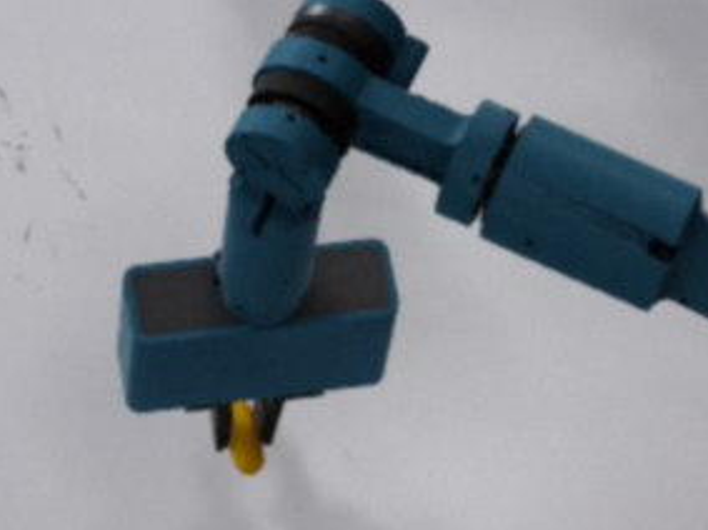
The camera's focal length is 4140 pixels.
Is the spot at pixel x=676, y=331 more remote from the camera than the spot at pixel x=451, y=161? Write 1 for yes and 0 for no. 1
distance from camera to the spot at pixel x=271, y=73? ~206 centimetres.
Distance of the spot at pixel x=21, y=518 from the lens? ~232 centimetres.
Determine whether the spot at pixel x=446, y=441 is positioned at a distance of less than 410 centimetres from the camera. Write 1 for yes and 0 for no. 1
